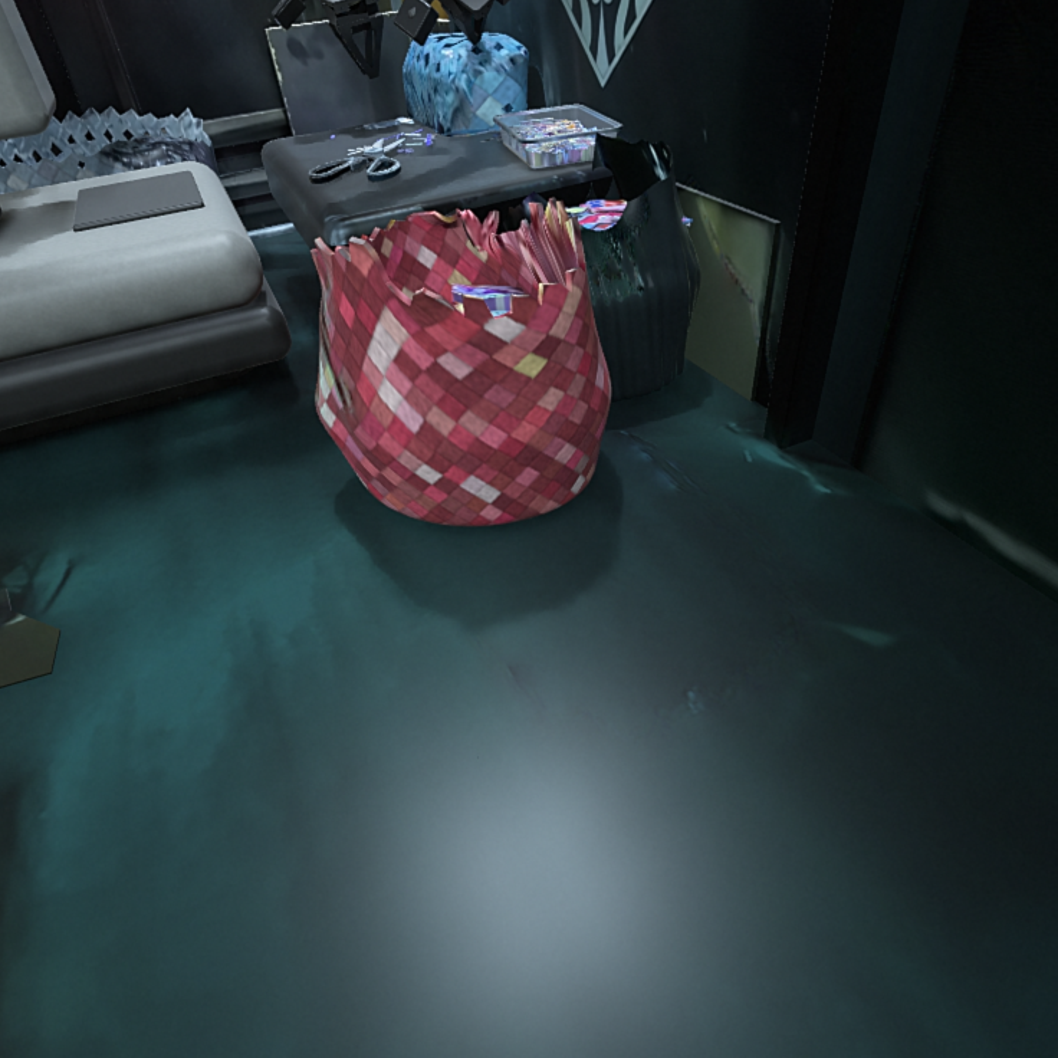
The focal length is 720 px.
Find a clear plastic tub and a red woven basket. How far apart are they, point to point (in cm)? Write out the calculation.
Clear plastic tub: at (552, 155), depth ≈ 85.1 cm
Red woven basket: at (437, 443), depth ≈ 59.7 cm
Gap in the image plane ≈ 39.1 cm
Depth gap = 85.1 - 59.7 = 25.4 cm
Total distance = √(gap in the image plane² + depth gap²) = √(39.1² + 25.4²) = 46.6 cm
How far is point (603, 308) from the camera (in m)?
0.747
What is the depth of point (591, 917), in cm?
41.1
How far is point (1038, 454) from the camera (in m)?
0.536
